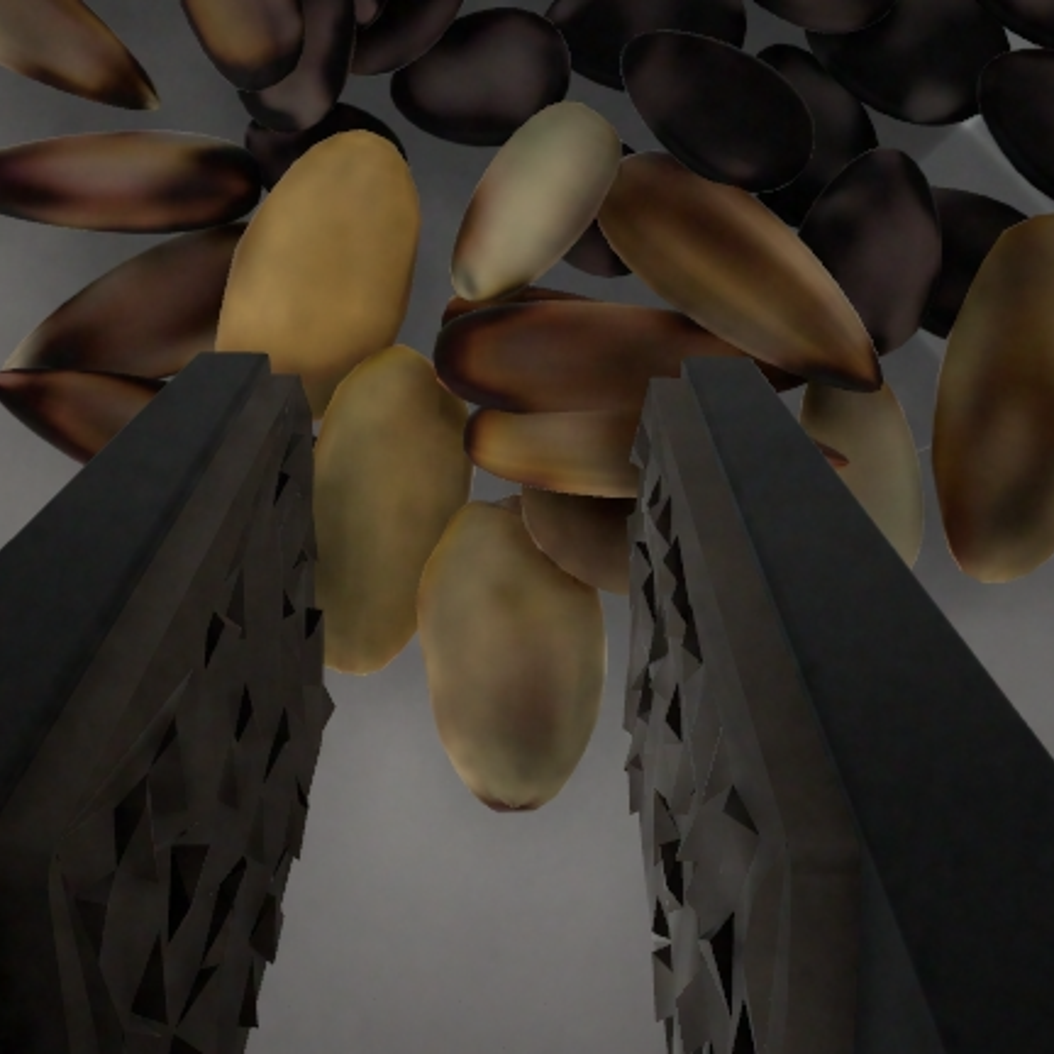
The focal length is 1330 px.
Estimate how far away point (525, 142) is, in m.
0.097
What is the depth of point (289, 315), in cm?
9.6
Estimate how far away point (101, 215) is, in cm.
10.0
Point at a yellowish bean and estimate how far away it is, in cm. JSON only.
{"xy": [506, 650], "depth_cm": 9.1}
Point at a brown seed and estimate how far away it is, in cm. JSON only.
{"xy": [791, 311], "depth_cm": 8.7}
